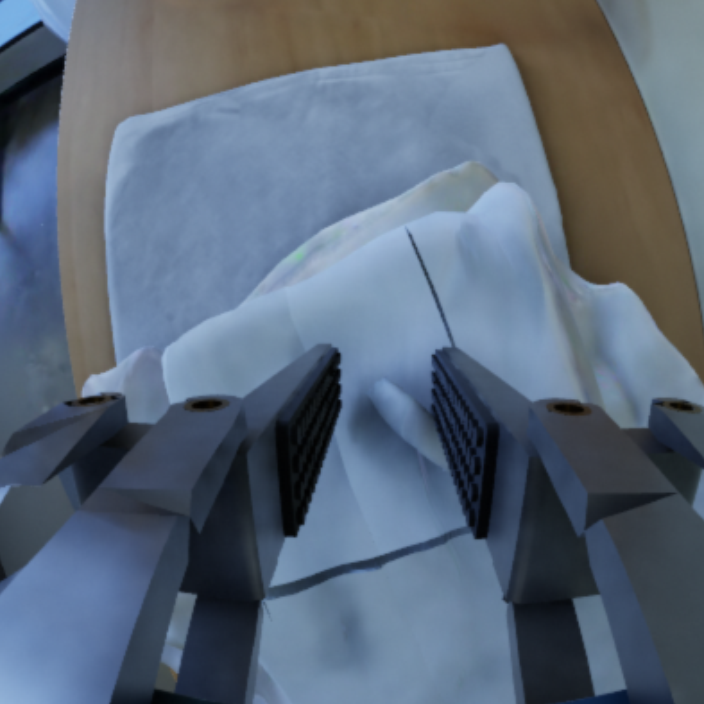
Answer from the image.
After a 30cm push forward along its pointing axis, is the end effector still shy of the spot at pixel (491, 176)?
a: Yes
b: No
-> b
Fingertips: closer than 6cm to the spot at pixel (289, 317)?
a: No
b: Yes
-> b
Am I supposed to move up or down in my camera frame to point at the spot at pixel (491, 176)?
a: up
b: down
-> a
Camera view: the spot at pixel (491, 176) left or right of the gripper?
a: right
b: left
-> a
